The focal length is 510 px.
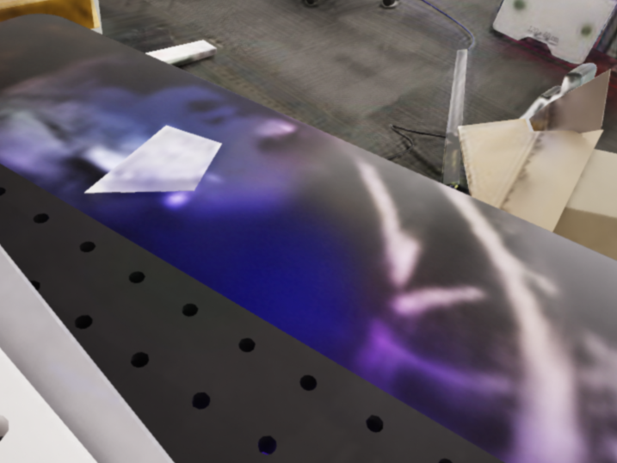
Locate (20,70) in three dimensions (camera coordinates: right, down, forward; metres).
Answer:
(-0.172, -0.096, 0.304)

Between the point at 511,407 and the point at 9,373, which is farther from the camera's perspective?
the point at 511,407

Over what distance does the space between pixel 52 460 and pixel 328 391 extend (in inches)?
3.83

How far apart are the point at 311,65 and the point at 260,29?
336 millimetres

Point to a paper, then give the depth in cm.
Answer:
(166, 153), 26.7 cm

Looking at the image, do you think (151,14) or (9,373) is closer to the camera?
(9,373)

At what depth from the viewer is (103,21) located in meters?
1.975

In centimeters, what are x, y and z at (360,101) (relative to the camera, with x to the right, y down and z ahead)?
(18.9, -47.4, 185.6)

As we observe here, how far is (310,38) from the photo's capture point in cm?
217.0

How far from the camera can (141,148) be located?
26.7 cm

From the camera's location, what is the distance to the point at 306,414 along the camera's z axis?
0.165 meters

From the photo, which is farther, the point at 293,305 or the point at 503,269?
the point at 503,269

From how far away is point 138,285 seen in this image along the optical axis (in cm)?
19.1

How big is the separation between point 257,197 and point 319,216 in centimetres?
3.3

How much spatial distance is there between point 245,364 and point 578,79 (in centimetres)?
127.6

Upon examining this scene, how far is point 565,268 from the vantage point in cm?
25.6

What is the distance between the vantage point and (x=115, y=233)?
208 millimetres

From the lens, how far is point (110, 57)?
13.10 inches
